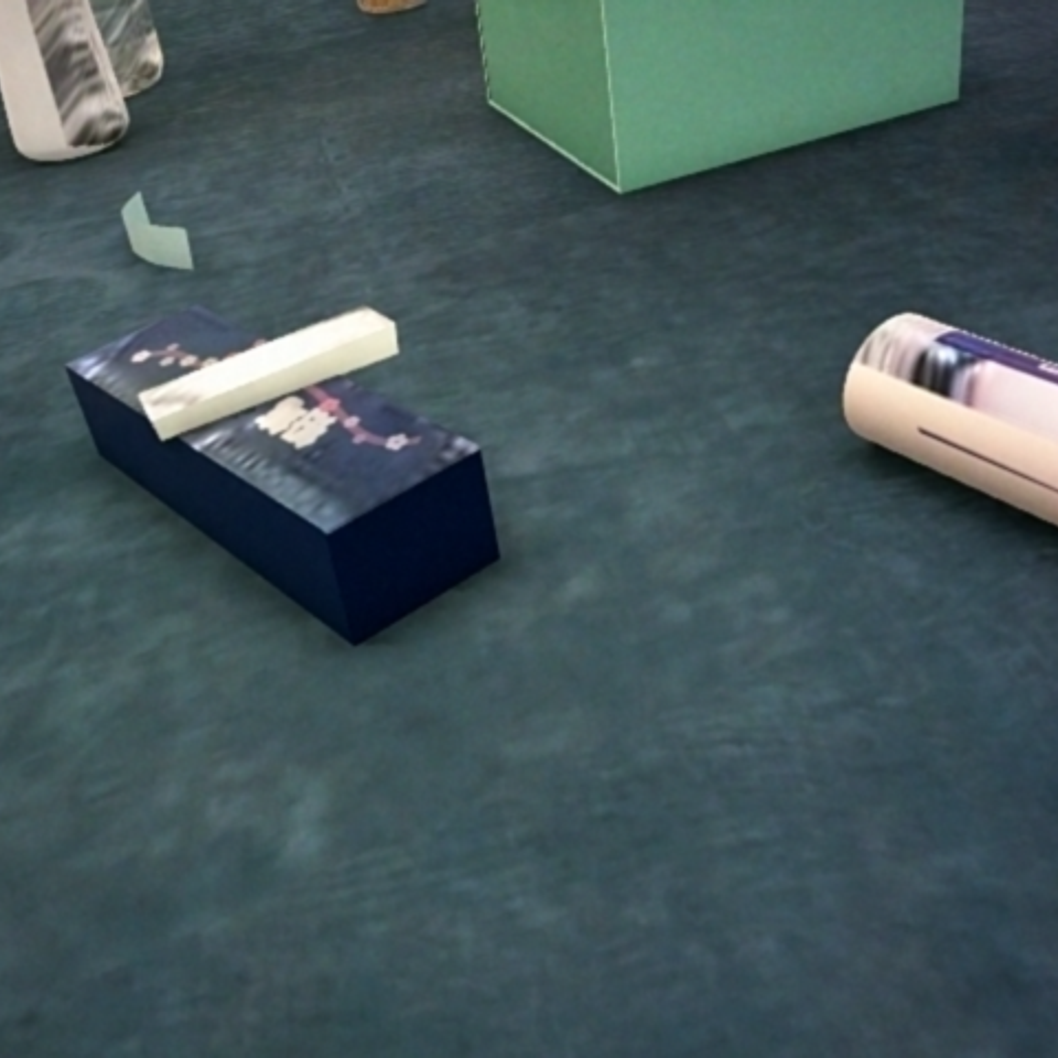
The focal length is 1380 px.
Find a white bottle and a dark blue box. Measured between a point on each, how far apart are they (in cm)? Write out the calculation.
White bottle: pixel (47, 106), depth ≈ 74.7 cm
Dark blue box: pixel (289, 486), depth ≈ 36.5 cm
Gap in the image plane ≈ 27.3 cm
Depth gap = 74.7 - 36.5 = 38.2 cm
Total distance = √(gap in the image plane² + depth gap²) = √(27.3² + 38.2²) = 47.0 cm
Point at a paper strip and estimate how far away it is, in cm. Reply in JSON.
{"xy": [168, 245], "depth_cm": 60.3}
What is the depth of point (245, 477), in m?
0.372
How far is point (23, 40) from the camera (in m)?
0.730
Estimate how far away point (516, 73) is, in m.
0.670
